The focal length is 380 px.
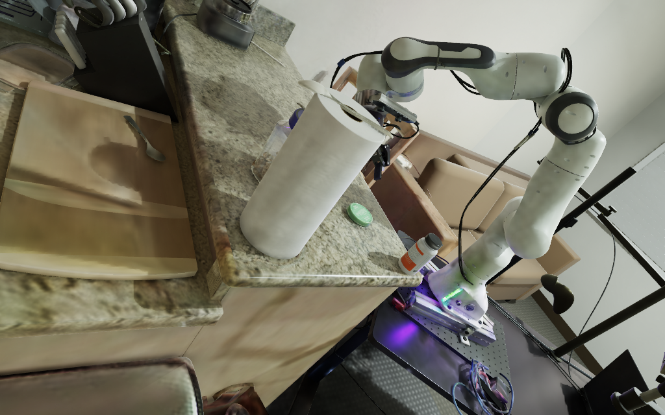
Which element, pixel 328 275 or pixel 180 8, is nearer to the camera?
pixel 328 275

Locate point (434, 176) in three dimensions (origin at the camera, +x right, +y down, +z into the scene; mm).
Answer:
(575, -177, 2120)

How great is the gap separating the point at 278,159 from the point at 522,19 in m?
1.98

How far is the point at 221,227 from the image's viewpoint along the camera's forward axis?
2.174ft

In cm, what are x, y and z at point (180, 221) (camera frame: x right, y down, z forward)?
(-30.0, 2.7, 74.3)

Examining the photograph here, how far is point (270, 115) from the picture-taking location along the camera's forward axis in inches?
42.33

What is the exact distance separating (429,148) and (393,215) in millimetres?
595

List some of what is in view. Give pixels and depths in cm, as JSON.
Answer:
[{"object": "cutting board", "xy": [93, 221], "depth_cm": 63.9}, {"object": "knife block", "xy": [132, 75], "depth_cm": 87.0}, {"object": "green metal jar lid", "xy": [359, 211], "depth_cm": 93.0}, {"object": "white plastic spoon", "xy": [313, 88], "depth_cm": 55.8}, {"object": "white paper towel roll", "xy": [286, 212], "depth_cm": 61.4}, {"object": "pill bottle", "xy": [410, 260], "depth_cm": 86.3}]

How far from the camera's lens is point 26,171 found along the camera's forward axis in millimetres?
636

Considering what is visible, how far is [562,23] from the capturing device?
2.12 metres

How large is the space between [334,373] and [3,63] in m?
1.62

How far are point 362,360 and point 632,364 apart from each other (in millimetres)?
1111

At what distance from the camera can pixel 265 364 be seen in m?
1.01

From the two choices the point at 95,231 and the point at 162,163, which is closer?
the point at 95,231

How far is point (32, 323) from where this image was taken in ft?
1.66

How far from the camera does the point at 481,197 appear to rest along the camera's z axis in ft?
7.99

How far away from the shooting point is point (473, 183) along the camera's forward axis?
2300mm

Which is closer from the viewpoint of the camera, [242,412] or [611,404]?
[242,412]
